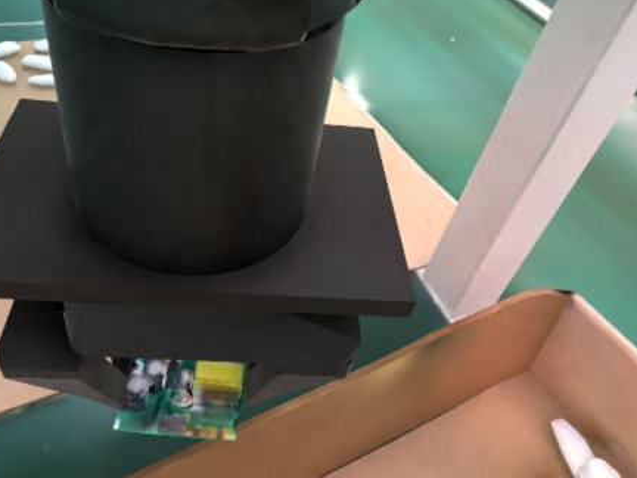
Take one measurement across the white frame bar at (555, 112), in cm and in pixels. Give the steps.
Actual size ≈ 5.3 cm
Opposite edges: (515, 85), (601, 142)
Size in pixels = √((601 − 515)² + (142 − 85)²) = 103 px
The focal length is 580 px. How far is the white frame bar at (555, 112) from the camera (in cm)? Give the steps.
Depth = focal length × actual size ÷ size in pixels = 580 × 5.3 ÷ 103 = 29.8 cm
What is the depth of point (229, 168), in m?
0.107
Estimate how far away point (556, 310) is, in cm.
33.4
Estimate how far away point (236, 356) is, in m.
0.142
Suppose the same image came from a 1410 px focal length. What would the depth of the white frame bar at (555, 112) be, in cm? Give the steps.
Depth = focal length × actual size ÷ size in pixels = 1410 × 5.3 ÷ 103 = 72.6 cm
